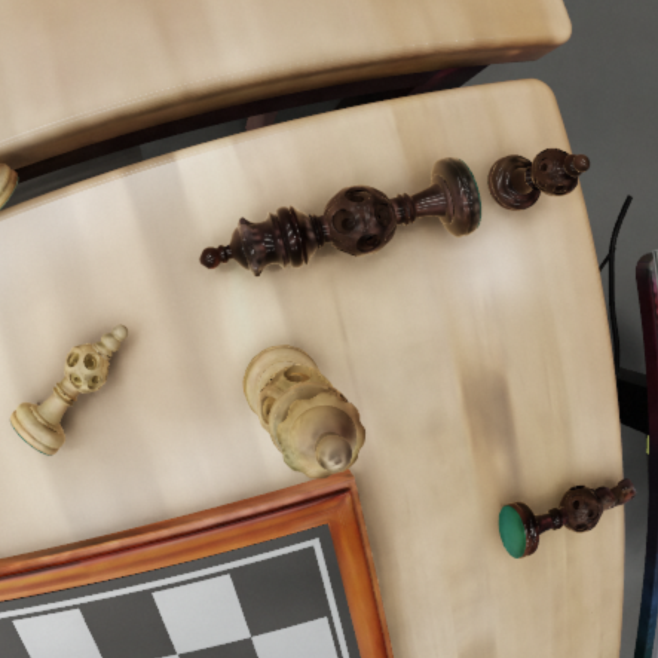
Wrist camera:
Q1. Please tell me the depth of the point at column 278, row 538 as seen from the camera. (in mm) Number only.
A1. 257

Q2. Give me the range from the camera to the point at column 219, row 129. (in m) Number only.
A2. 1.200

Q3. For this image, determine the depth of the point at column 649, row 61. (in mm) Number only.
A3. 1355

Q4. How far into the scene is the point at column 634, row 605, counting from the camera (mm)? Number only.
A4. 1526

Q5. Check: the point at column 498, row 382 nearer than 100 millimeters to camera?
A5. no

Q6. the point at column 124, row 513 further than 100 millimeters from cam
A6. yes

